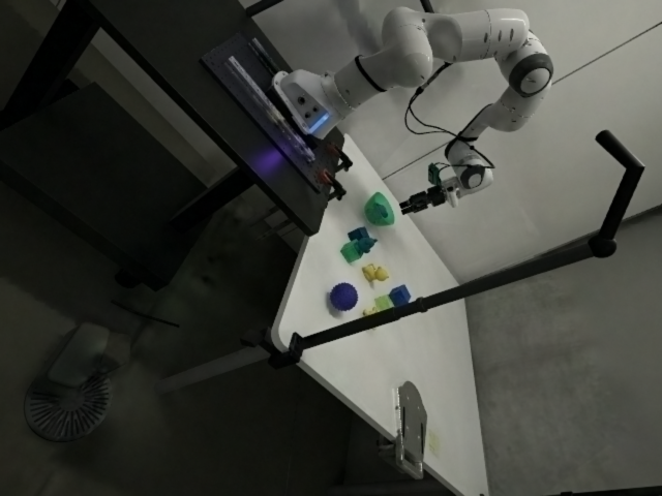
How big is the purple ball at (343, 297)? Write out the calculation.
Actual size ≈ 8.1 cm
Edge pixels: (343, 283), (343, 311)
Apparent size = 311 - 283 = 28 px
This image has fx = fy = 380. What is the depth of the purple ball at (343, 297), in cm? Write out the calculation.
Distance from the camera = focal length * actual size / apparent size = 380 * 8.1 / 28 = 109.9 cm
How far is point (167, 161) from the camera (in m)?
1.561
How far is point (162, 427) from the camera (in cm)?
133.3
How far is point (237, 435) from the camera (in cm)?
155.1
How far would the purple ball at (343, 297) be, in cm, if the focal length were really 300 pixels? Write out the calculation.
Distance from the camera = focal length * actual size / apparent size = 300 * 8.1 / 28 = 86.8 cm
